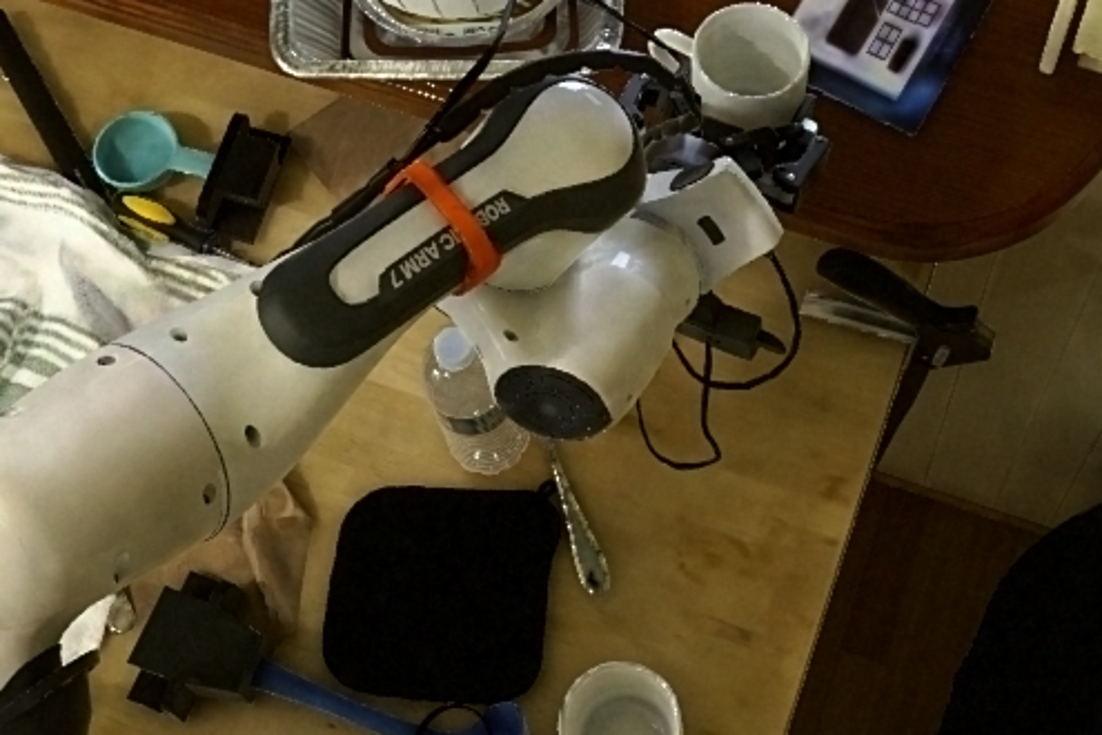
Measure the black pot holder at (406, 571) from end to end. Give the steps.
True size ~ 16.5 cm
Endpoints: (329, 578), (547, 595)
Apparent size = sqrt((547 - 329)**2 + (595 - 578)**2) = 219 px
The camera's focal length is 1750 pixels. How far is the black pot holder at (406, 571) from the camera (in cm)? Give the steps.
Depth = focal length * true size / apparent size = 1750 * 16.5 / 219 = 131.8 cm
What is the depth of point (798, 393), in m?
1.375
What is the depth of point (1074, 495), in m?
2.100
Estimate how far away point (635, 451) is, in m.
1.359
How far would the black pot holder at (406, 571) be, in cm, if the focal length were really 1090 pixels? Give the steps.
Depth = focal length * true size / apparent size = 1090 * 16.5 / 219 = 82.1 cm
